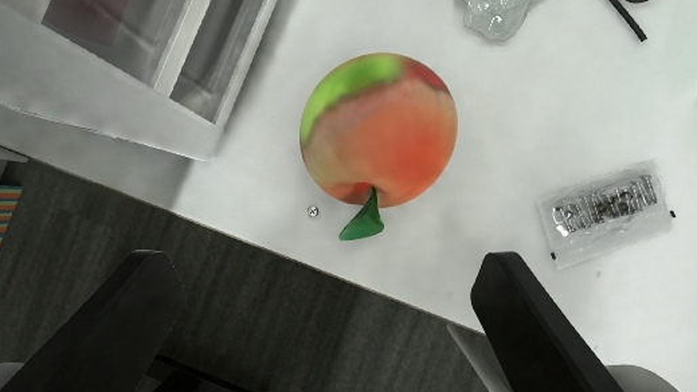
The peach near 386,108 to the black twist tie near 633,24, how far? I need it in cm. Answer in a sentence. The black twist tie near 633,24 lies at a distance from the peach near 386,108 of about 19.1 cm.
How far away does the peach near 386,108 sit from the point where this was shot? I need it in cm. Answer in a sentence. In camera coordinates, the peach near 386,108 has a depth of 11.0 cm.
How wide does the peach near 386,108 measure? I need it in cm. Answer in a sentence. From the image, the width of the peach near 386,108 is estimated at 7.0 cm.
